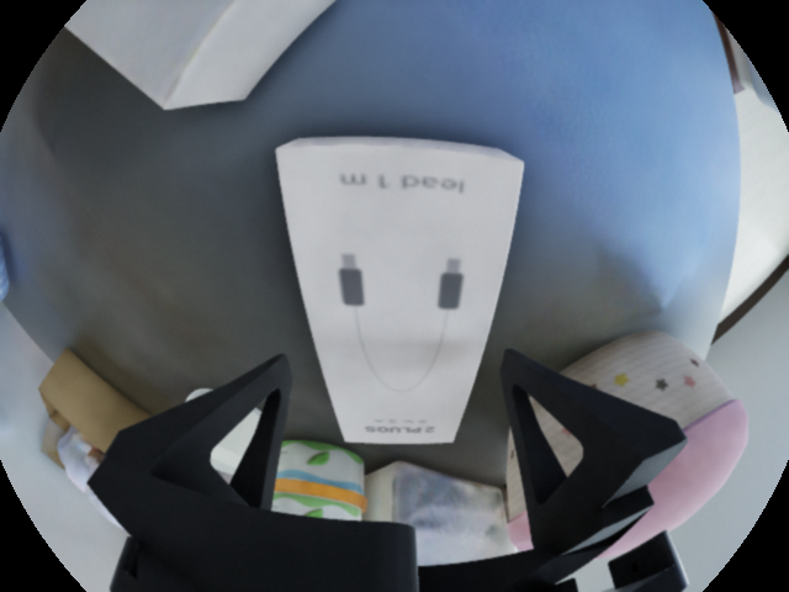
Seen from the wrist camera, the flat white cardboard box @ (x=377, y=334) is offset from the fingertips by 0.7 centimeters to the left.
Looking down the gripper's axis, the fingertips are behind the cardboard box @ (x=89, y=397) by 1.6 centimeters.
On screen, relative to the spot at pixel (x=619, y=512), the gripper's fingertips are higher.
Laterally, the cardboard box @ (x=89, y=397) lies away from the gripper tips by 32.5 centimeters to the left.
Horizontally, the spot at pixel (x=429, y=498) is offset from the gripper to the right.
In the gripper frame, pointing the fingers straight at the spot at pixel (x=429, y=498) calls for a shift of 3.3 centimeters to the right and 20.3 centimeters down.
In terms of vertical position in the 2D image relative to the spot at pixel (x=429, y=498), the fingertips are further up.
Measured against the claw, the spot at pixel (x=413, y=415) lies right.
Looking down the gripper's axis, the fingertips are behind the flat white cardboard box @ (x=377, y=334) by 0.7 centimeters.
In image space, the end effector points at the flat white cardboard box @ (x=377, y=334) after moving up.
